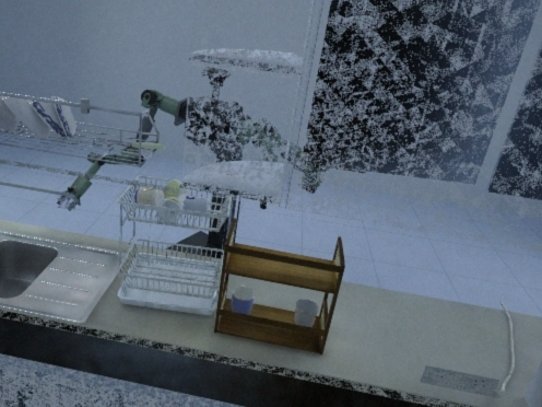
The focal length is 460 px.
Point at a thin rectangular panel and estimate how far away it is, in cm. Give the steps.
Location: (463, 381)
Edges: (423, 373), (495, 388)
Size in the image = √((495 - 423)² + (388 - 373)²) = 74 px
Real size ≈ 22.6 cm
Depth = focal length × real size / size in the image = 460 × 22.6 / 74 = 140.5 cm
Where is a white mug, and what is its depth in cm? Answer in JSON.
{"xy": [303, 316], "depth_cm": 169.3}
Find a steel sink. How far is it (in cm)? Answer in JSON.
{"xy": [65, 276], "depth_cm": 191.3}
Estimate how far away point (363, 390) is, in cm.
154.4
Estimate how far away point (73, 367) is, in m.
1.748
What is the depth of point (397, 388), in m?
1.526
